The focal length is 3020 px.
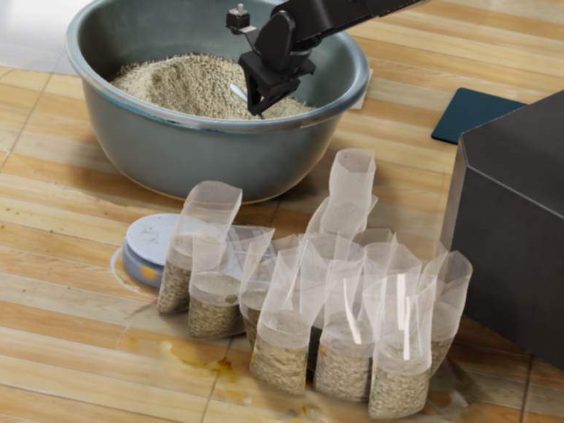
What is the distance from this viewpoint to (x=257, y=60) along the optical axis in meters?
4.231

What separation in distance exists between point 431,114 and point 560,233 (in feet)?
2.520

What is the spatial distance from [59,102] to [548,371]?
901 mm

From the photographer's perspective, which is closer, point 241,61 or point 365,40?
point 241,61

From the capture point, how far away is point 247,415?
3807 mm

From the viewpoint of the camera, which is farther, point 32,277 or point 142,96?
point 142,96

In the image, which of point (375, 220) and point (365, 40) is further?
point (365, 40)

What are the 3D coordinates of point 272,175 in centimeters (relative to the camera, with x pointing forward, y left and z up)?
(422.1, 1.3, 5.0)

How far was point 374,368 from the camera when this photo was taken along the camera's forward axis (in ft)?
12.504

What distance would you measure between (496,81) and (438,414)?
3.195ft

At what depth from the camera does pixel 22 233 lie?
4117 millimetres

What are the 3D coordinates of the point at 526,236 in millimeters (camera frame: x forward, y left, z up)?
(3894, -316, -33)

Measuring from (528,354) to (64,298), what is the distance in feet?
2.037

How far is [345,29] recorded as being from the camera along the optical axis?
4.110 m

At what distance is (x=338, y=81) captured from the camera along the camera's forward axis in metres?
4.376

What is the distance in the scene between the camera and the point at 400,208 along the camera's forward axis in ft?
14.181

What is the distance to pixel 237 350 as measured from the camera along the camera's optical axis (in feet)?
12.911

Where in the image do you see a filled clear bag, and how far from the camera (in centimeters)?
(399,389), 380.6 centimeters
